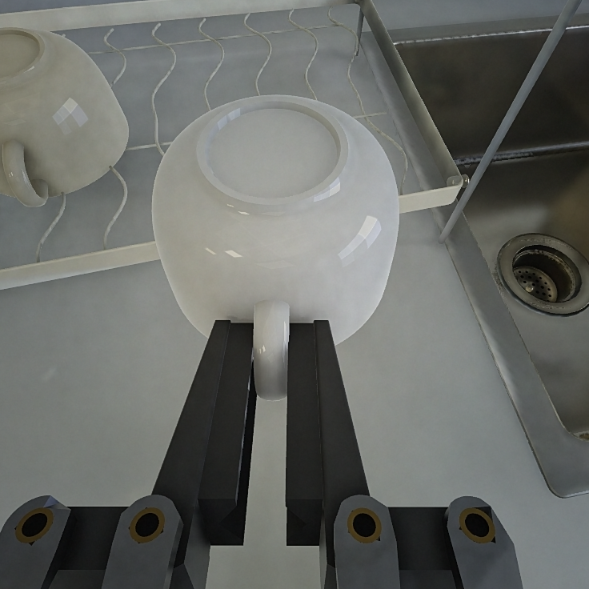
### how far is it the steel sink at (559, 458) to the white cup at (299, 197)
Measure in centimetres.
Around 22.1 centimetres

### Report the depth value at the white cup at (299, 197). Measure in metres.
Around 0.112 metres

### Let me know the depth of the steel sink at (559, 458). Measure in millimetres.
Around 228 millimetres

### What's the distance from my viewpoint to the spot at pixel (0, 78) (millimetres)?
Around 212 millimetres

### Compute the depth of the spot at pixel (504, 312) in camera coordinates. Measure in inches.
Around 10.7 inches

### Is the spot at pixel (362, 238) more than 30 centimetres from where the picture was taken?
Nope

